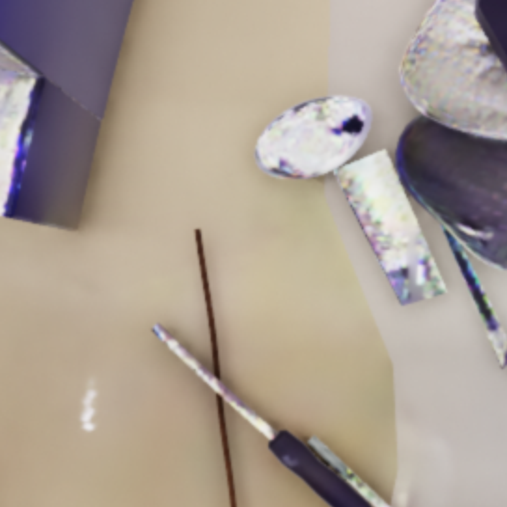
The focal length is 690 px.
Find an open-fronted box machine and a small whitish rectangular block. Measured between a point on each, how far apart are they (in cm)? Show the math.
Open-fronted box machine: pixel (10, 84), depth ~ 23.6 cm
Small whitish rectangular block: pixel (401, 254), depth ~ 30.4 cm
Difference in the image plane ~ 16.5 cm
Depth difference = 30.4 - 23.6 = 6.8 cm
Total distance = sqrt(difference in the image plane**2 + depth difference**2) = sqrt(16.5**2 + 6.8**2) = 17.8 cm
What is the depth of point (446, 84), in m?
0.278
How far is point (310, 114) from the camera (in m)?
0.284
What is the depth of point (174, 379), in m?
0.296
